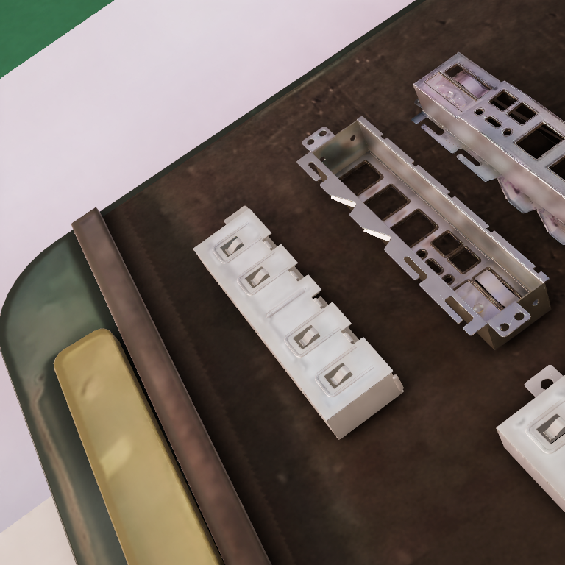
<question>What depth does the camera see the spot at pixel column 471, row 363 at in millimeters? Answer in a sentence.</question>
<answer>I'd say 378 millimetres.</answer>
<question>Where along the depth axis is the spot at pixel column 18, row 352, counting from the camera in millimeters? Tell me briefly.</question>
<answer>Maybe 468 millimetres.</answer>
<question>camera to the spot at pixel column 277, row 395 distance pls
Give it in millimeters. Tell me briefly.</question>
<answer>Roughly 400 millimetres from the viewpoint.</answer>
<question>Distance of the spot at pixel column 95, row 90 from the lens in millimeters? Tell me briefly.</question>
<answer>Roughly 793 millimetres from the viewpoint.</answer>
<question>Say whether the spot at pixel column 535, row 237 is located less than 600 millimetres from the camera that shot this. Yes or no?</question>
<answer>yes</answer>
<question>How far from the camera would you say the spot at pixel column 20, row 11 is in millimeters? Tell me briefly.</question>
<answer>Roughly 2038 millimetres from the viewpoint.</answer>
